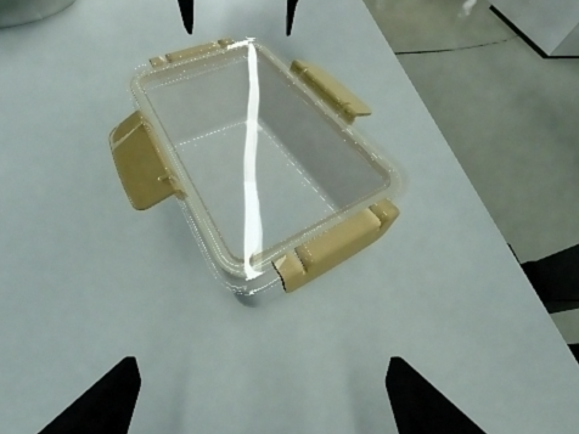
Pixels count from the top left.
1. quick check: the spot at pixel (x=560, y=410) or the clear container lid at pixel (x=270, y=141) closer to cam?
the clear container lid at pixel (x=270, y=141)
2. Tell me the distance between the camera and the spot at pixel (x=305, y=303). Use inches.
7 inches
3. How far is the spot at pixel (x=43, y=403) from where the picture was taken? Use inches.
5 inches
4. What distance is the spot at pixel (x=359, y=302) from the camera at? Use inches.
7 inches
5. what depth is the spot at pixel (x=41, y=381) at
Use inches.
6 inches
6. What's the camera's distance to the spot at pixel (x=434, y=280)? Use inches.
8 inches
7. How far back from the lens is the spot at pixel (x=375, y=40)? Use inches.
14 inches
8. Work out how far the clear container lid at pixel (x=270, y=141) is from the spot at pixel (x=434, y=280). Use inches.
6 inches
